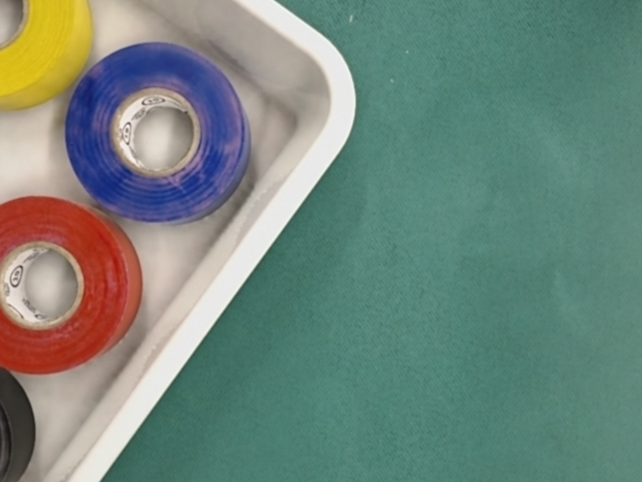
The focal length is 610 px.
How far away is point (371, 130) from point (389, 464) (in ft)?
0.497

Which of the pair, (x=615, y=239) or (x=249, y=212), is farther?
(x=615, y=239)

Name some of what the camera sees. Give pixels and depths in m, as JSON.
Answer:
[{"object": "blue tape", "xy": [149, 73], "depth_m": 0.258}, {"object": "yellow tape", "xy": [42, 56], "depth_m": 0.259}]

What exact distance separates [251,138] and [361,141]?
49mm

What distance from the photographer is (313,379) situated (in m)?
0.272

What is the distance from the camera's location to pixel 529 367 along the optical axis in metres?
0.270

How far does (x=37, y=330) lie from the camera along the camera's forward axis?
0.835 feet

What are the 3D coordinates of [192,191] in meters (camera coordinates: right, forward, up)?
(-0.053, 0.256, 0.020)

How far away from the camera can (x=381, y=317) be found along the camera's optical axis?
0.273 m

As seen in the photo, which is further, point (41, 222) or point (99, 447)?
point (41, 222)

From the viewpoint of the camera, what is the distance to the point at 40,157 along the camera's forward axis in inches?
10.89

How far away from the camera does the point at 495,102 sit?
0.276 m

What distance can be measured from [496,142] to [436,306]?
0.260 feet

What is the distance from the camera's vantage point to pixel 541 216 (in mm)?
273

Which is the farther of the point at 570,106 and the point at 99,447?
the point at 570,106

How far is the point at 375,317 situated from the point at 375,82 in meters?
0.106

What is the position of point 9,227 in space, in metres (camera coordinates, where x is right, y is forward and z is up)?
(-0.129, 0.256, 0.005)

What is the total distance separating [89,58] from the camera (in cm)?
27.9
